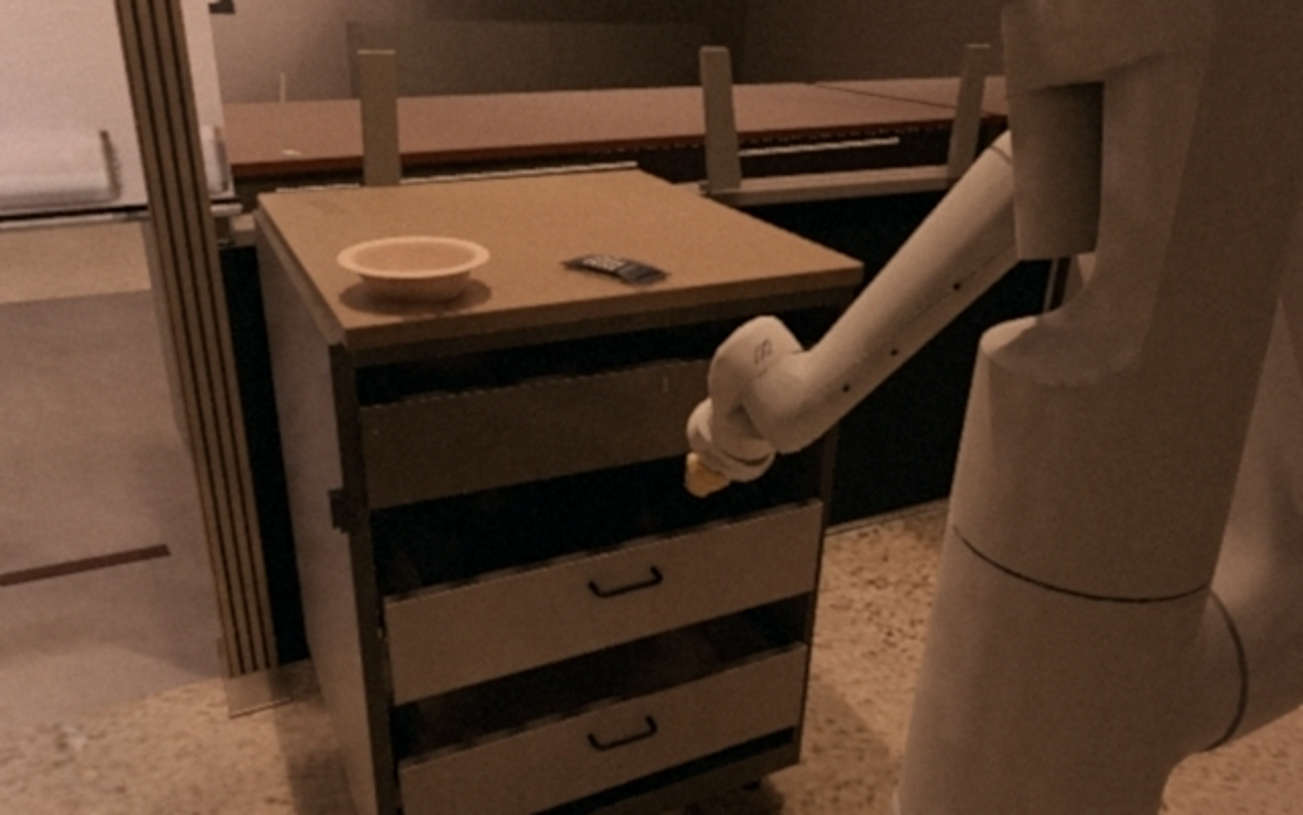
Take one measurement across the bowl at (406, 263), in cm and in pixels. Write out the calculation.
Real size ≈ 12.2 cm
Edge pixels: (348, 269), (470, 269)
Apparent size = 470 - 348 = 122 px
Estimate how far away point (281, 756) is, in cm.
166.8
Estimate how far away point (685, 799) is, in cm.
150.4
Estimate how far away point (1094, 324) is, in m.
0.485
